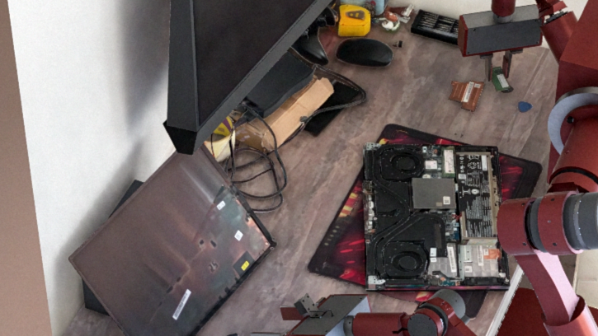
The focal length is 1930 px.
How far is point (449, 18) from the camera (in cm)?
396.7
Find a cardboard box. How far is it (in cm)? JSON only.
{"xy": [302, 99], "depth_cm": 373.8}
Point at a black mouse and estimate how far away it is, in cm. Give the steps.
Pixel: (362, 55)
Endpoints: (336, 48), (393, 55)
Span in the image = √((393 - 336)² + (55 - 48)²) = 57 px
Physical span ≈ 11.5 cm
Depth = focal length × physical span / span in the image = 1930 × 11.5 / 57 = 389.4 cm
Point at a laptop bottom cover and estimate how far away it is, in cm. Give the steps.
Pixel: (171, 270)
Endpoints: (126, 200), (226, 301)
Span in the image = √((226 - 126)² + (301 - 200)²) = 142 px
Physical span ≈ 25.8 cm
Depth = focal length × physical span / span in the image = 1930 × 25.8 / 142 = 350.7 cm
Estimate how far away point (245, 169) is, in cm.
363.7
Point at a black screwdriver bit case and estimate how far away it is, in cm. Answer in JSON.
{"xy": [447, 25], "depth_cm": 395.4}
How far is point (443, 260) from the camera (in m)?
3.439
